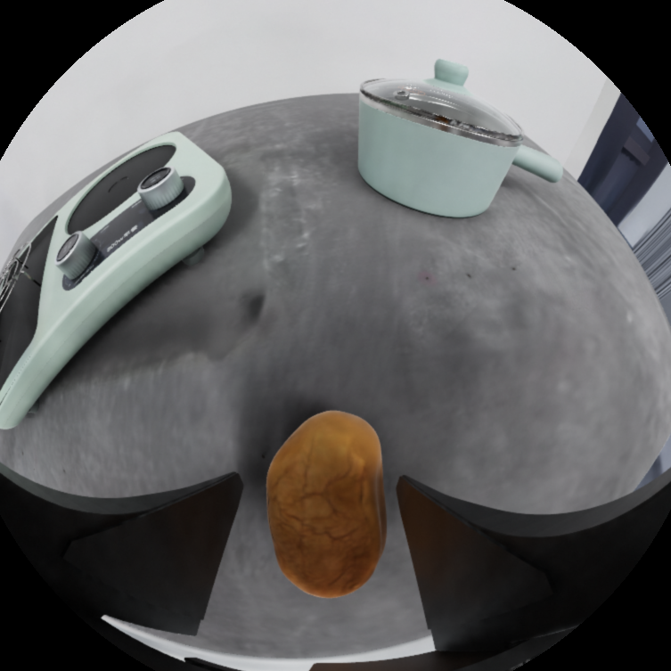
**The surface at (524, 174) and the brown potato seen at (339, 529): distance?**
468 millimeters

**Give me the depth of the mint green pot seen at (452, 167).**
157 millimeters

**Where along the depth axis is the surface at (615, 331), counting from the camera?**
164 millimeters

